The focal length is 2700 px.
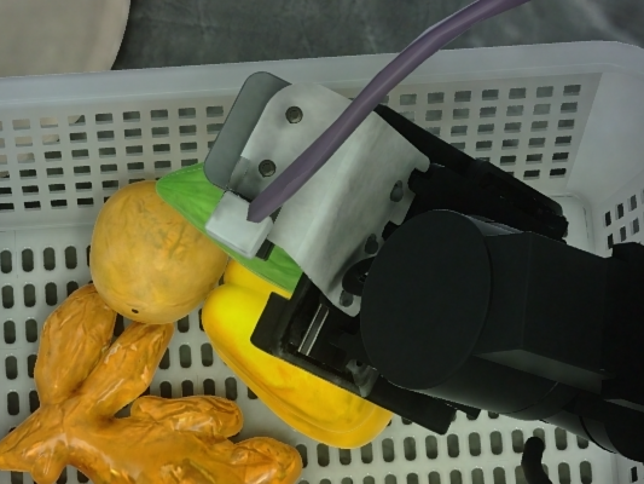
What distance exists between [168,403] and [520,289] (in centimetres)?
37.7

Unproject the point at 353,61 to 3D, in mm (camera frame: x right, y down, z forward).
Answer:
(13, -75, 1115)

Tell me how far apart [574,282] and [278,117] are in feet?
0.422

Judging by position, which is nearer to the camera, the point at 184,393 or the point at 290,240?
the point at 290,240

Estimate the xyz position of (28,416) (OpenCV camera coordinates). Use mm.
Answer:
(-128, 76, 1176)

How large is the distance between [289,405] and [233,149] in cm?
25.1

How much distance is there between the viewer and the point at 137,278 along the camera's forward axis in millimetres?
1135

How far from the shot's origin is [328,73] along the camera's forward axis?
3.651 ft

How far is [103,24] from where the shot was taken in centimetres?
121.4

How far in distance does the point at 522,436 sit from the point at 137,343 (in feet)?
0.577

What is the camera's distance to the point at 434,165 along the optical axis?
37.04 inches

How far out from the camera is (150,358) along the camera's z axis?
1164 millimetres

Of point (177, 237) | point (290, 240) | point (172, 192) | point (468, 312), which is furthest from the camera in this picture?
point (177, 237)

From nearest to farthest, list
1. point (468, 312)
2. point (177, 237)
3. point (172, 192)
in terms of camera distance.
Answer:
point (468, 312) < point (172, 192) < point (177, 237)

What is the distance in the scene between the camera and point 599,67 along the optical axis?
3.674ft

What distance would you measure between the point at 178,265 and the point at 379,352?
30.3 centimetres

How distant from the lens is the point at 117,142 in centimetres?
113.9

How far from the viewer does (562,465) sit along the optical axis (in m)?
1.190

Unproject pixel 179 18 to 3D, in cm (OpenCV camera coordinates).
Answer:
(-6.5, -10.1, 122.8)

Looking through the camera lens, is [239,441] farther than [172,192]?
Yes

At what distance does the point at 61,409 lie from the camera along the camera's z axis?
115.4cm

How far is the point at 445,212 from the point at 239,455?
33.9cm

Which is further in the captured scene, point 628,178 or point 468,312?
point 628,178
